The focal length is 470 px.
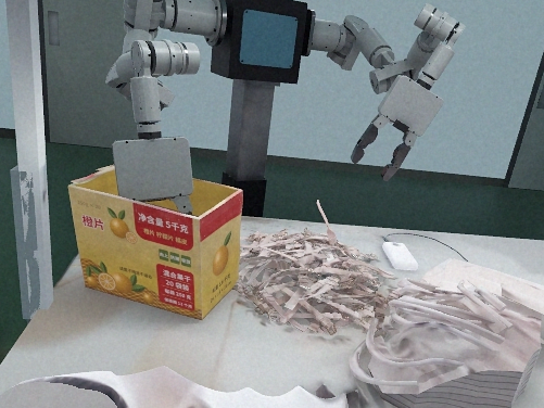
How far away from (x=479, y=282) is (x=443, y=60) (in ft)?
2.064

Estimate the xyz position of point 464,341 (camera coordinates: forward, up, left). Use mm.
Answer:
(852, -256, -359)

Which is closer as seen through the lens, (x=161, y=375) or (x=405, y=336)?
(x=161, y=375)

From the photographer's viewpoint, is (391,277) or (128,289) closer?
(128,289)

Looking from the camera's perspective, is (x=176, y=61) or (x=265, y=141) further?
(x=265, y=141)

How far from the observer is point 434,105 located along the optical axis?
136.2 centimetres

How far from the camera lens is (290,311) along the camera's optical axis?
1.044m

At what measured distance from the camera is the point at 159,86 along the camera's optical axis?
127.0 centimetres

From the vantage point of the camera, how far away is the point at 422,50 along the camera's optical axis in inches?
56.06

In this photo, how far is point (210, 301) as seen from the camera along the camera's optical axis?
3.357 feet

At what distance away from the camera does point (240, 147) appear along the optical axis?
1780 millimetres

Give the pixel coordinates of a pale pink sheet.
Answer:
[533, 304]

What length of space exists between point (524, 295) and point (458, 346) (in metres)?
0.356

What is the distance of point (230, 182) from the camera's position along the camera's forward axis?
1849mm

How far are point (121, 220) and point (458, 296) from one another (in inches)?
28.31

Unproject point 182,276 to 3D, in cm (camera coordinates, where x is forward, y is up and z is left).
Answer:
(96.1, -14.7, 18.1)

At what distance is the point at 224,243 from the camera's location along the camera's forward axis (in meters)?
1.021

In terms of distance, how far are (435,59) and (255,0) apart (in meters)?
0.643
